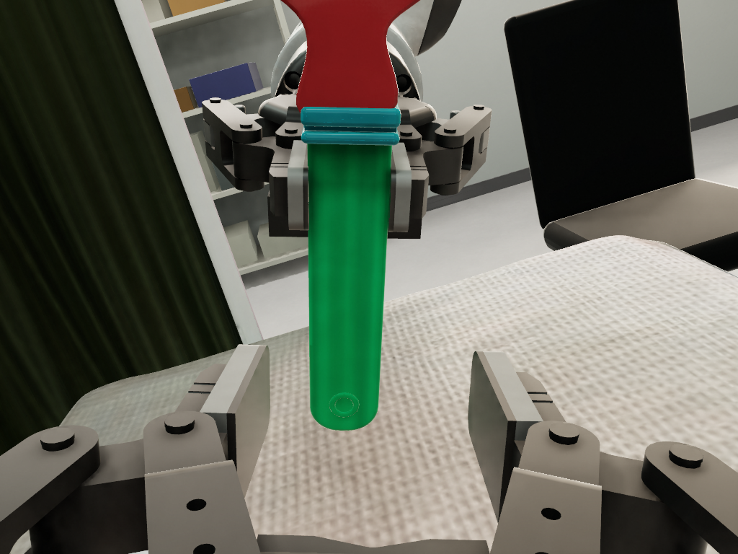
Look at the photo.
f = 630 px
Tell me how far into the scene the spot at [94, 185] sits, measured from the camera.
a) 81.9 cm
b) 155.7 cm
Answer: a) 81.9 cm
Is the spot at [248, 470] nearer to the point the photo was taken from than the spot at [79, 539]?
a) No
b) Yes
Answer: a) No
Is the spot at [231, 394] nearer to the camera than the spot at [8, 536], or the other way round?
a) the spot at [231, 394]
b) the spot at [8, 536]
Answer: b) the spot at [8, 536]
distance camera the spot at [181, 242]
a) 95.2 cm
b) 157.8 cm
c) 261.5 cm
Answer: a) 95.2 cm
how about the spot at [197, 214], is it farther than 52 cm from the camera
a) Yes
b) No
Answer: a) Yes
